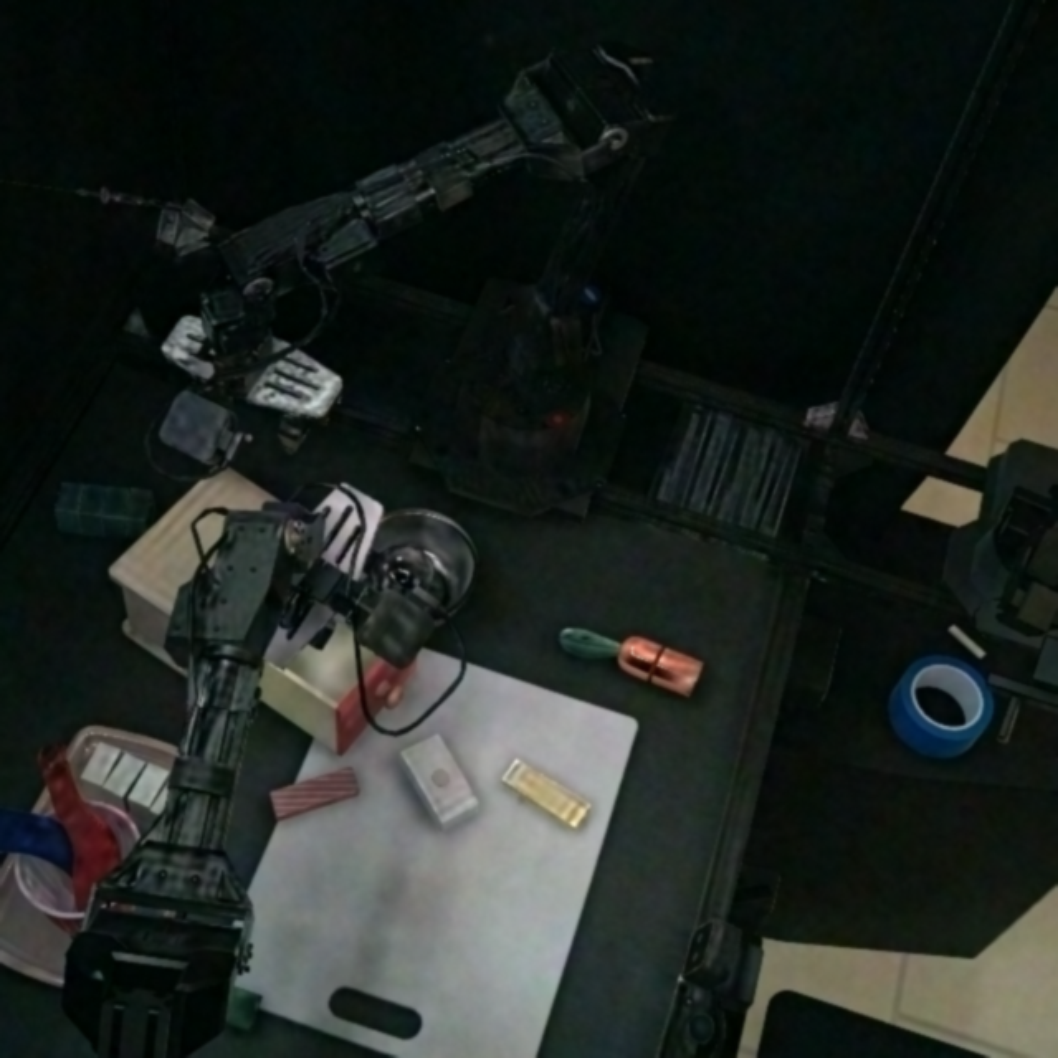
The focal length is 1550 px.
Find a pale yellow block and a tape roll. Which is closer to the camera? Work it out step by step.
Pale yellow block: at (521, 779), depth ≈ 138.5 cm
Tape roll: at (921, 671), depth ≈ 169.1 cm
Compare the depths: 138.5 < 169.1
Closer to the camera: pale yellow block
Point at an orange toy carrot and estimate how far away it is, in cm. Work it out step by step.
Position in the image: (640, 658)
Edges: (563, 630), (697, 678)
Apparent size = sqrt((697 - 563)^2 + (678 - 630)^2) = 142 px
True size ≈ 13.3 cm
Depth = focal length * true size / apparent size = 1550 * 13.3 / 142 = 145.2 cm
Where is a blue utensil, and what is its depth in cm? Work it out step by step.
Position in the image: (33, 837)
Edges: (31, 856), (46, 816)
Apparent size = sqrt((46 - 31)^2 + (856 - 816)^2) = 43 px
True size ≈ 3.1 cm
Depth = focal length * true size / apparent size = 1550 * 3.1 / 43 = 111.7 cm
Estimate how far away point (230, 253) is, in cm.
119.1
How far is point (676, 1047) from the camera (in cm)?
129.0
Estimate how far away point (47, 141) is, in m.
1.360
